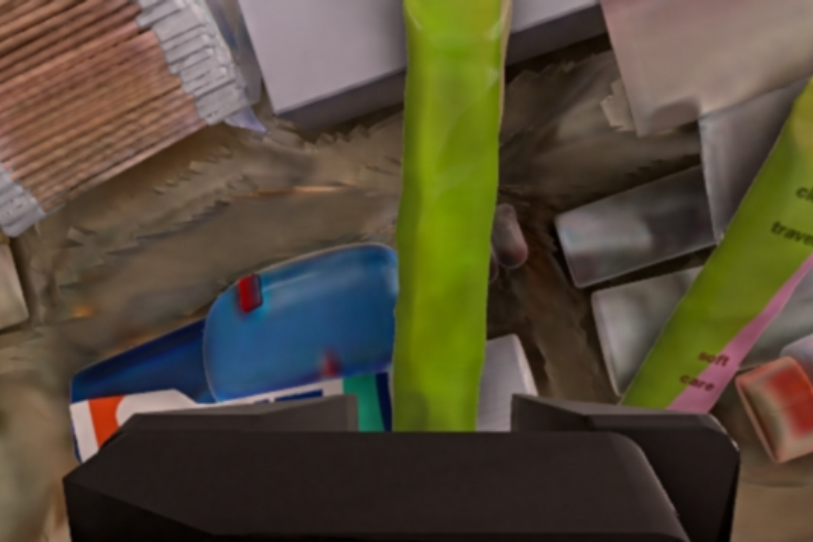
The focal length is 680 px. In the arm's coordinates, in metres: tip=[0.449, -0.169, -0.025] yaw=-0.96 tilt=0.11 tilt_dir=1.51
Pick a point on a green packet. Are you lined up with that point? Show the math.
Green packet: at (442, 69)
Going straight down, the gripper lands at: (442, 392)
Error right in the picture ~ 0.002 m
Error up in the picture ~ 0.084 m
Picture right, in the arm's axes = (cos(yaw), sin(yaw)) = (cos(-0.96), sin(-0.96)) = (0.574, -0.819)
Picture up, in the arm's axes = (-sin(yaw), cos(yaw)) = (0.819, 0.574)
Move = error right * picture right + error up * picture up = 0.002 * (0.574, -0.819) + 0.084 * (0.819, 0.574) = (0.070, 0.047) m
New position = tip + move = (0.449, -0.169) + (0.070, 0.047) = (0.519, -0.122) m
Length of the move = sqrt(0.070**2 + 0.047**2) = 0.084 m
Lined up (within 0.02 m)? 0.084 >= 0.02, so no
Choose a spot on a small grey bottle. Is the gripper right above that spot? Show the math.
Small grey bottle: at (670, 228)
Going straight down, the gripper lands at: (442, 392)
Error right in the picture ~ 0.064 m
Error up in the picture ~ 0.043 m
Picture right, in the arm's axes = (cos(yaw), sin(yaw)) = (cos(-0.96), sin(-0.96)) = (0.574, -0.819)
Picture up, in the arm's axes = (-sin(yaw), cos(yaw)) = (0.819, 0.574)
Move = error right * picture right + error up * picture up = 0.064 * (0.574, -0.819) + 0.043 * (0.819, 0.574) = (0.072, -0.028) m
New position = tip + move = (0.449, -0.169) + (0.072, -0.028) = (0.521, -0.197) m
Length of the move = sqrt(0.072**2 + (-0.028)**2) = 0.077 m
Lined up (within 0.02 m)? 0.077 >= 0.02, so no
